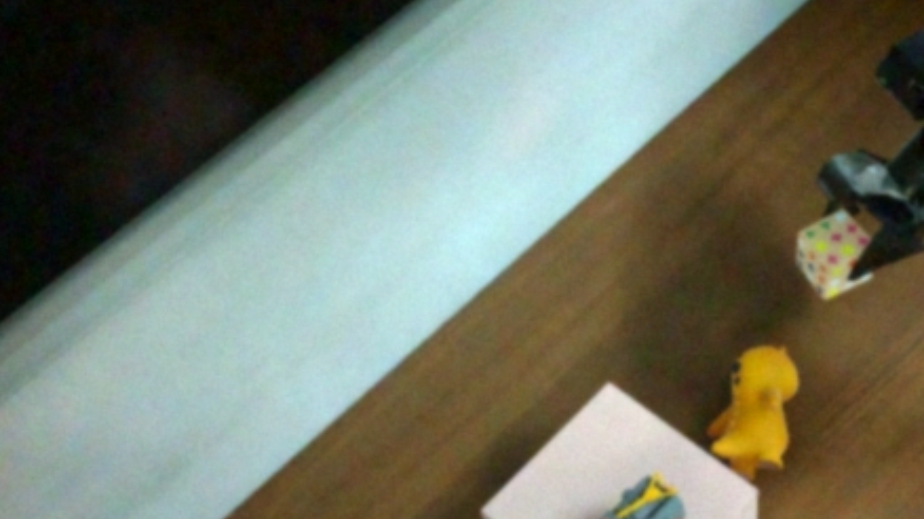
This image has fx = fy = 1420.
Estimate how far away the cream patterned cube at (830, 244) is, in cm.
145.9
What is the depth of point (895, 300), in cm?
153.0
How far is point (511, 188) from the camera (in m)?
1.516
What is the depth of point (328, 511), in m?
1.459
